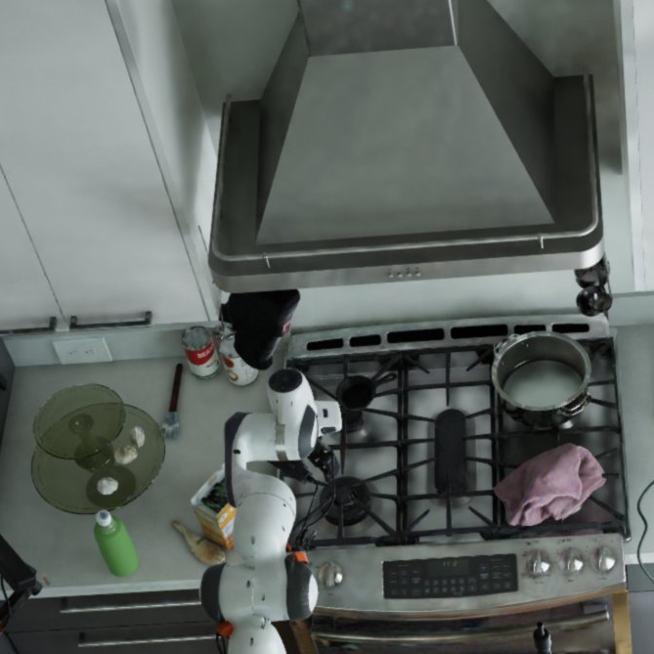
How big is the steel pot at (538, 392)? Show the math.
True size ≈ 21.6 cm
Opposite edges: (492, 379), (589, 379)
Apparent size = 589 - 492 = 97 px
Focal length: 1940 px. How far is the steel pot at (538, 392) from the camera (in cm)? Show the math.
Distance = focal length × true size / apparent size = 1940 × 21.6 / 97 = 432.0 cm
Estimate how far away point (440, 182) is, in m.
3.688
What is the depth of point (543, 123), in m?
3.823
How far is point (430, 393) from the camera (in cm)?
454.5
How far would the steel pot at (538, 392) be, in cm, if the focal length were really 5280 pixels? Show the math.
Distance = focal length × true size / apparent size = 5280 × 21.6 / 97 = 1175.8 cm
